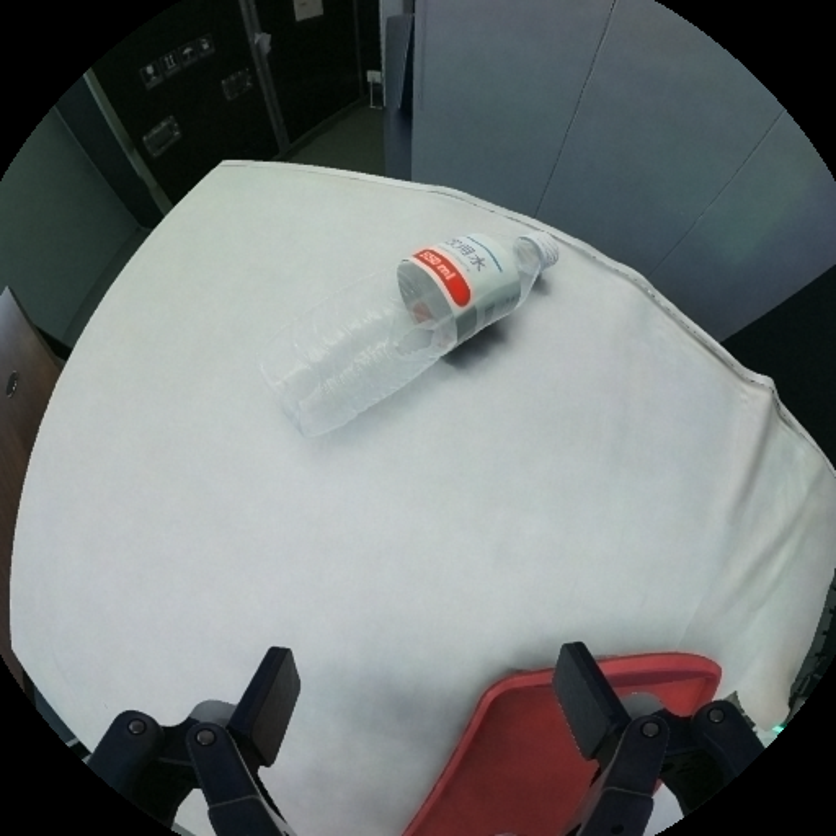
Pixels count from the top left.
Question: Sideways, where's the clear plastic bottle at pixel (345, 350) compared to the fingertips? Tell me briefly.
Answer: About 39 millimeters to the left, I think.

Question: Would moving the gripper 100 millimeters in its pointing direction leave it still before the clear plastic bottle at pixel (345, 350)? Write 1 for yes and 0 for no.
Answer: 0

Question: State the distance between the gripper fingertips and the surface at (346, 575). Tell me briefly.
Answer: Around 109 millimeters to the surface at (346, 575).

Question: aligned with the surface at (381, 604) within 30 millimeters? Write 1 for yes and 0 for no.
Answer: 0

